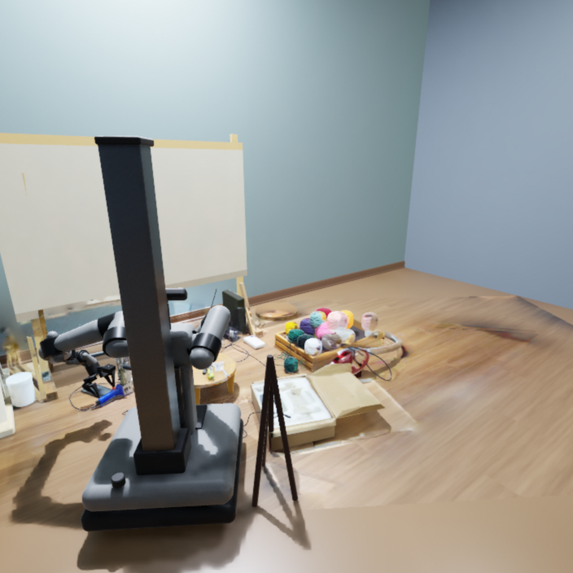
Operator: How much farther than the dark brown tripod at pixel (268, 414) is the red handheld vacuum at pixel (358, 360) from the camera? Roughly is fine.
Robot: 0.8 m
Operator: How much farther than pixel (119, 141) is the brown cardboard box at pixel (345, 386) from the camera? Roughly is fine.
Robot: 1.0 m
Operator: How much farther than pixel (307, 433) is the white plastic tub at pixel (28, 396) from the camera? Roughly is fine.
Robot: 0.3 m
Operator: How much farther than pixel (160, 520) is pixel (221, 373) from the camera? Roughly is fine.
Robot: 0.7 m
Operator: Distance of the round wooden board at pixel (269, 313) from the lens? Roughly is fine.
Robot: 3.1 m
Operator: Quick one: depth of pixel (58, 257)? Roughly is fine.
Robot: 2.0 m
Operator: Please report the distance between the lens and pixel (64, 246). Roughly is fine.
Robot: 2.0 m
